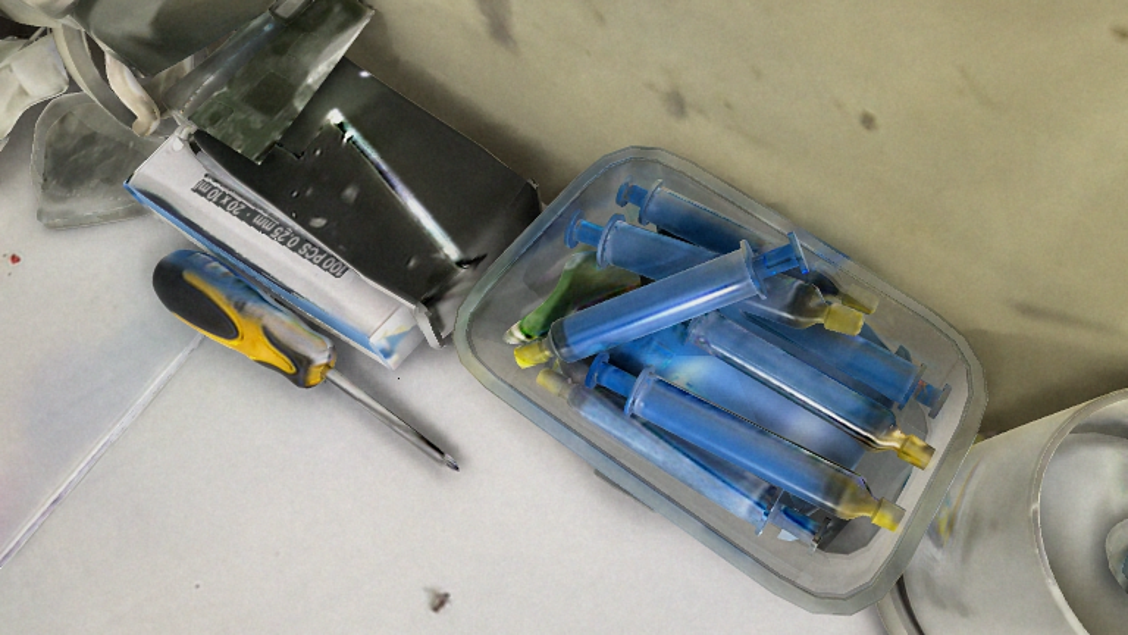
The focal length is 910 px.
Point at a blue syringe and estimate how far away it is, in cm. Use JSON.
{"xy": [693, 287], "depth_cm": 30.5}
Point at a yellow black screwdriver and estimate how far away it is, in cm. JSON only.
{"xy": [240, 313], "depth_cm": 38.8}
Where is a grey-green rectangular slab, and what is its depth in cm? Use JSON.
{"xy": [276, 99], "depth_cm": 40.2}
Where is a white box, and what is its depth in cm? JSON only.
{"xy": [234, 219], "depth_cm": 39.9}
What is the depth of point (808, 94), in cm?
27.1
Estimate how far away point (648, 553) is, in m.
0.36
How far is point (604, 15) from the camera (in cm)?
30.7
